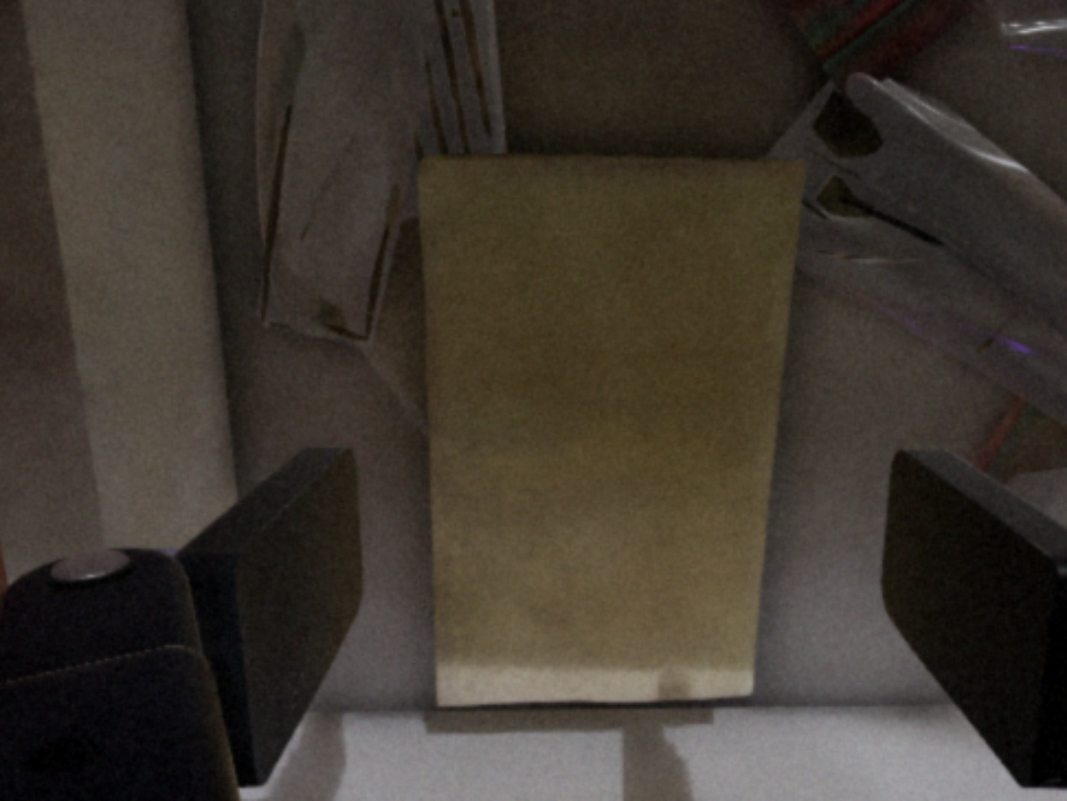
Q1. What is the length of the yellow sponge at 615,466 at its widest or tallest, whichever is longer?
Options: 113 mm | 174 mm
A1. 113 mm

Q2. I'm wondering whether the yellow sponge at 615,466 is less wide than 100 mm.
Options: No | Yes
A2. Yes

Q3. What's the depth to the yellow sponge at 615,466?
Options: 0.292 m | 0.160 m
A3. 0.160 m

